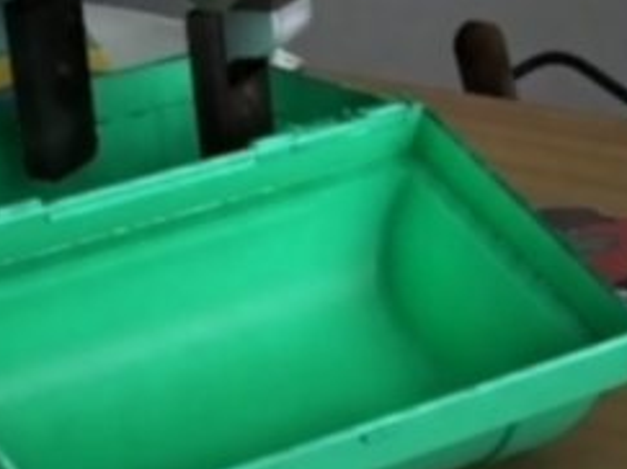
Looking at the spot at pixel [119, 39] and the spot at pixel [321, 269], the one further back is the spot at pixel [119, 39].
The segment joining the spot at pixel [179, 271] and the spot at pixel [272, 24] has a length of 2 in.
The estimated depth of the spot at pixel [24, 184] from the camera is 27 in.
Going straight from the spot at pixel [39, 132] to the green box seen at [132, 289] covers 2 in.
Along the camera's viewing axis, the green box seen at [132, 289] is 25 in out.
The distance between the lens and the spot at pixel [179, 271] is 25 in.
